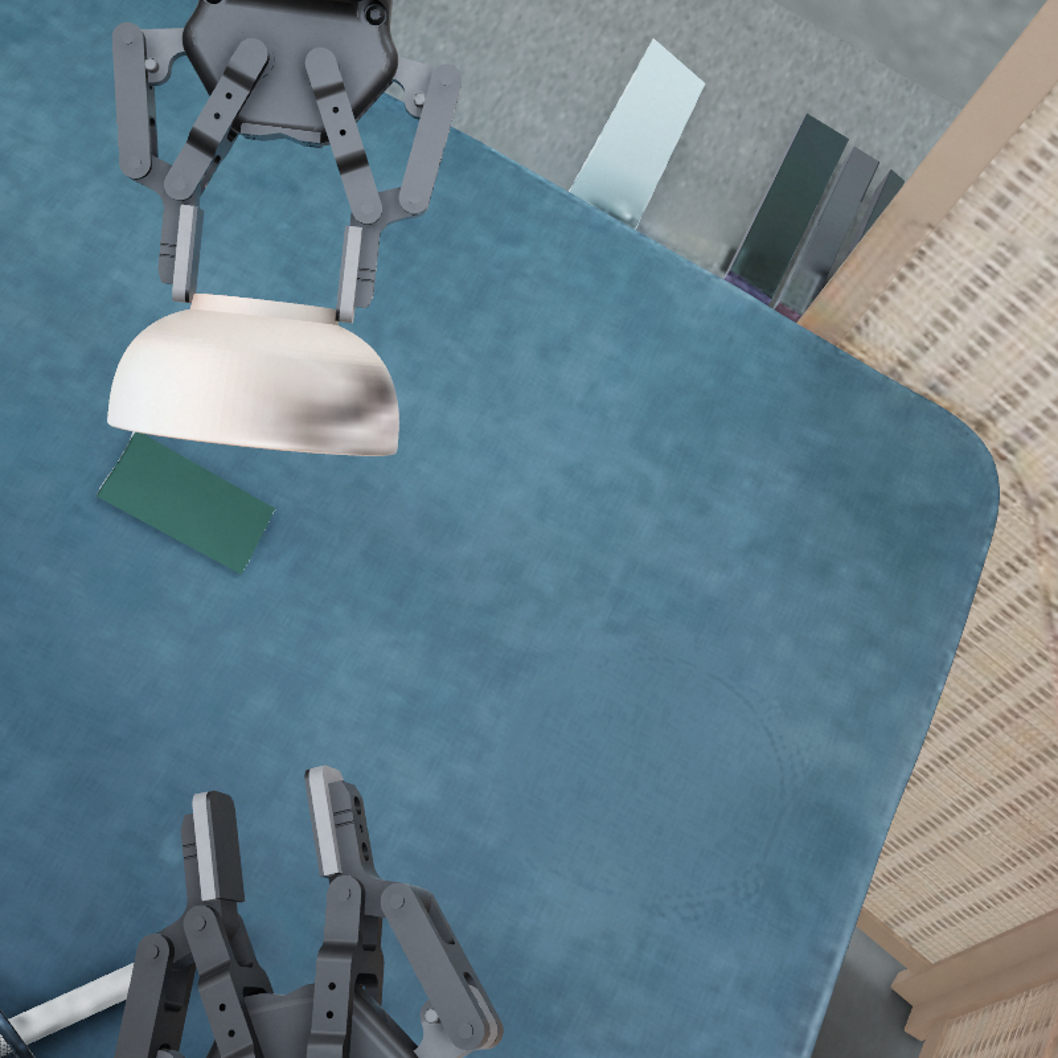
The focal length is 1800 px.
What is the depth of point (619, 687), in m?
0.985
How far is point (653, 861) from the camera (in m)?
0.948
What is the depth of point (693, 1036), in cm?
91.4
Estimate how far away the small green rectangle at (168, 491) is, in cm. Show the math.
True size ≈ 8.6 cm
Edge pixels: (116, 463), (259, 540)
Size in pixels = √((259 - 116)² + (540 - 463)²) = 162 px
Depth = focal length · true size / size in pixels = 1800 · 8.6 / 162 = 95.6 cm
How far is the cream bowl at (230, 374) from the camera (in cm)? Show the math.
True size ≈ 10.7 cm
Edge pixels: (121, 358), (395, 389)
Size in pixels = √((395 - 121)² + (389 - 358)²) = 276 px
Depth = focal length · true size / size in pixels = 1800 · 10.7 / 276 = 69.8 cm
